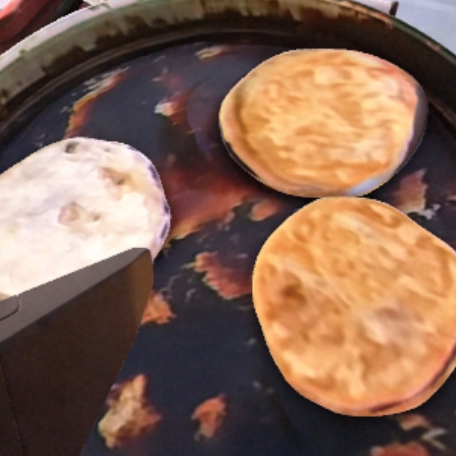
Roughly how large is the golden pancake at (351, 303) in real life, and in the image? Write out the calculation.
True size ≈ 17.7 cm
Endpoints: (264, 243), (451, 372)
Size in the image = √((451 - 264)² + (372 - 243)²) = 227 px
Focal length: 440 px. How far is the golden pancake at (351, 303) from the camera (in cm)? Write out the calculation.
Distance = focal length · true size / size in the image = 440 · 17.7 / 227 = 34.3 cm
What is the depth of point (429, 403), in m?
0.334
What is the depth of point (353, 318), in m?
0.346
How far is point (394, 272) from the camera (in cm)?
36.2
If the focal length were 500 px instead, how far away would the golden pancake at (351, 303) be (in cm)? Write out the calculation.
Distance = focal length · true size / size in the image = 500 · 17.7 / 227 = 39.0 cm
